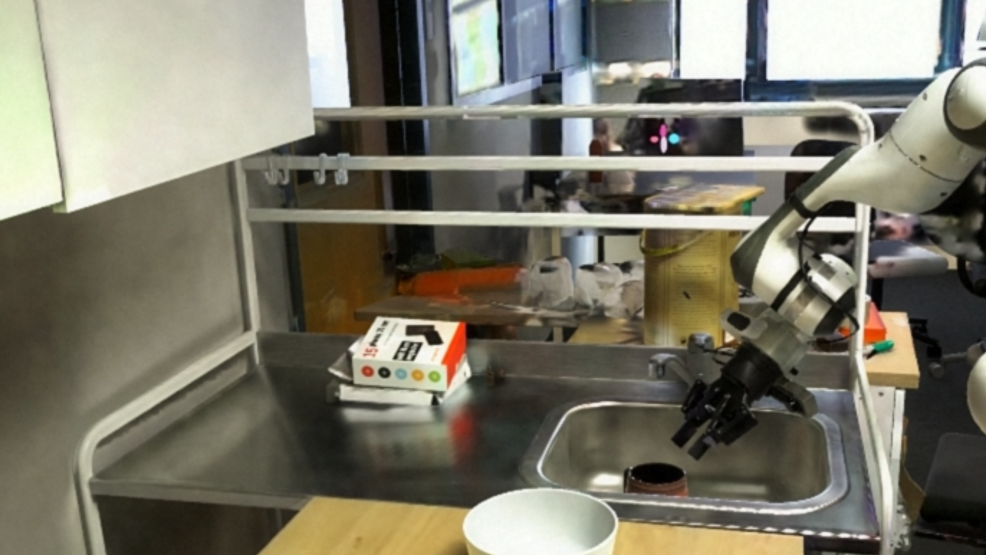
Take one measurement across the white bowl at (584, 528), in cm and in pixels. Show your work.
Physical size ≈ 16.5 cm
Opposite edges: (465, 540), (614, 536)
Size in the image = √((614 - 465)² + (540 - 536)²) = 149 px
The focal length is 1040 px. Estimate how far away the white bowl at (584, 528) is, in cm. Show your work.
Distance = focal length · physical size / size in the image = 1040 · 16.5 / 149 = 115.2 cm
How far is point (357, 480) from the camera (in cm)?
148.6
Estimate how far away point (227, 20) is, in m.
1.29
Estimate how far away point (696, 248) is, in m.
1.88
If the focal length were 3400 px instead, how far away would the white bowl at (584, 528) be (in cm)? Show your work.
Distance = focal length · physical size / size in the image = 3400 · 16.5 / 149 = 376.5 cm
